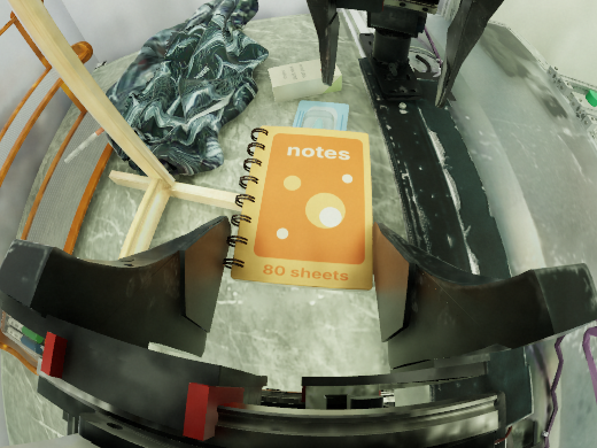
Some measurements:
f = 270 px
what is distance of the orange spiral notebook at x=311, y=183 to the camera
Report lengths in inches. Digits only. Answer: 6.3
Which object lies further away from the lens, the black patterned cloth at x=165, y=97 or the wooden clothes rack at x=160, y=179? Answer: black patterned cloth
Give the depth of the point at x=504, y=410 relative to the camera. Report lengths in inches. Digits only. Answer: 7.3
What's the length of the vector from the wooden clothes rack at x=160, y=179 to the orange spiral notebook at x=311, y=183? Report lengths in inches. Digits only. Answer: 8.8
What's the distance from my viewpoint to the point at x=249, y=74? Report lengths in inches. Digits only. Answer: 14.9
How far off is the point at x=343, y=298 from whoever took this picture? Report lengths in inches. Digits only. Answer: 10.7
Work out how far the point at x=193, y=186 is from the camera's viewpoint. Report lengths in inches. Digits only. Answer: 12.3
